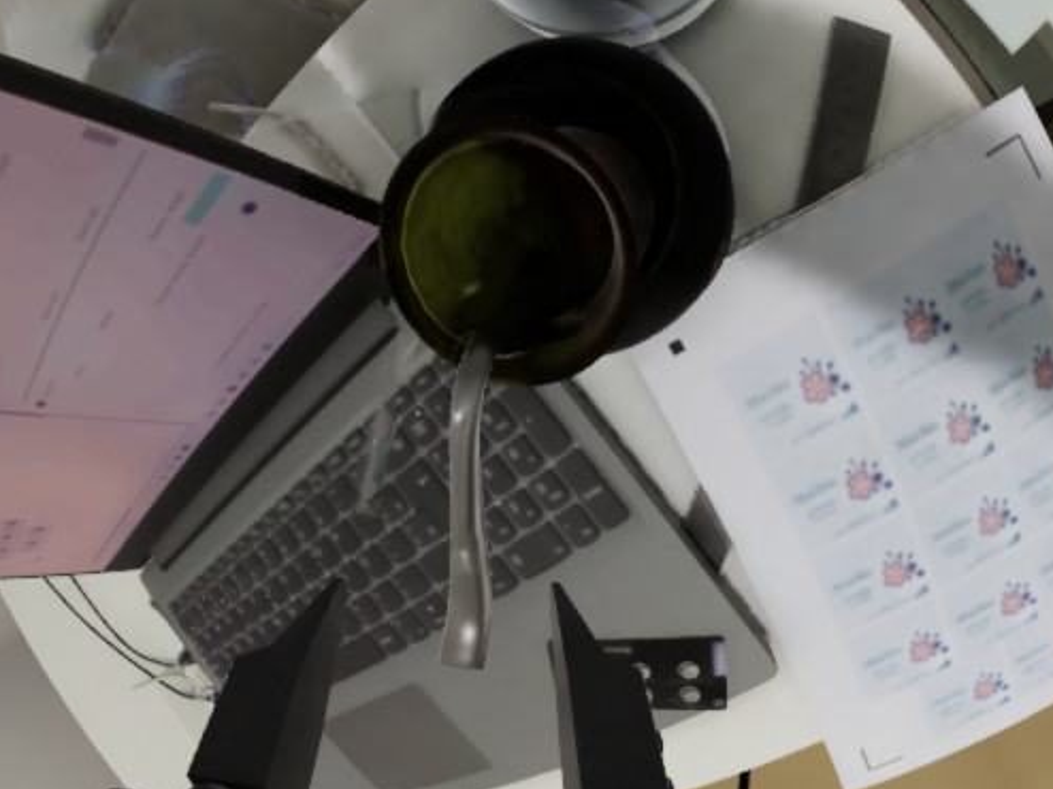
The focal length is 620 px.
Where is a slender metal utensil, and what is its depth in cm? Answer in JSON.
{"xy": [457, 632], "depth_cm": 14.1}
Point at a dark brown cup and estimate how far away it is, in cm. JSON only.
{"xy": [529, 182], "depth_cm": 15.7}
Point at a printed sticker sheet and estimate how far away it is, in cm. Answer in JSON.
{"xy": [877, 344], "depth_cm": 21.4}
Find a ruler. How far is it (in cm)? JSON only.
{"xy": [851, 56], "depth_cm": 20.1}
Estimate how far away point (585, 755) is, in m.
0.075
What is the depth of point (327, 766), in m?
0.353
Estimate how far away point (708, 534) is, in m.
0.253
